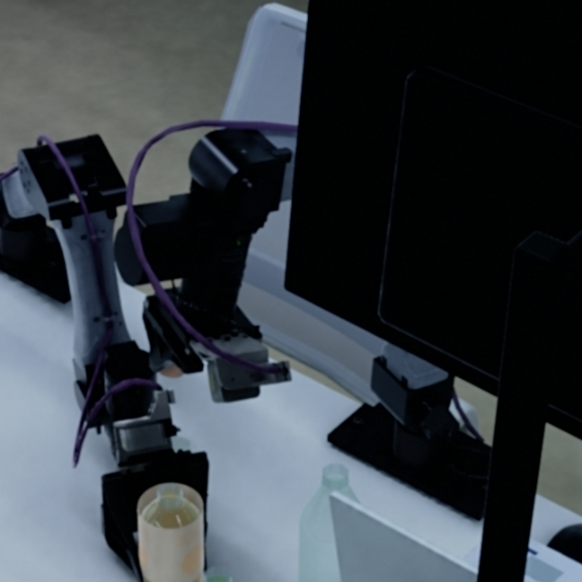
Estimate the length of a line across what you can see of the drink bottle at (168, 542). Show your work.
True span ≈ 6.6 cm
Endpoints: (139, 543), (203, 541)
Span in the image = √((203 - 139)² + (543 - 541)²) = 64 px
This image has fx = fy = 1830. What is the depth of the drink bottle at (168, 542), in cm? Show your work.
Distance = focal length · true span / span in the image = 1830 · 6.6 / 64 = 188.7 cm
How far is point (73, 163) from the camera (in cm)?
201.2
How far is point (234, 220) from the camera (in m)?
1.660
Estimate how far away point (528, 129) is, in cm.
127.3
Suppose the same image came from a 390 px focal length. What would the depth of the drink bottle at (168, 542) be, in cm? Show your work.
Distance = focal length · true span / span in the image = 390 · 6.6 / 64 = 40.2 cm
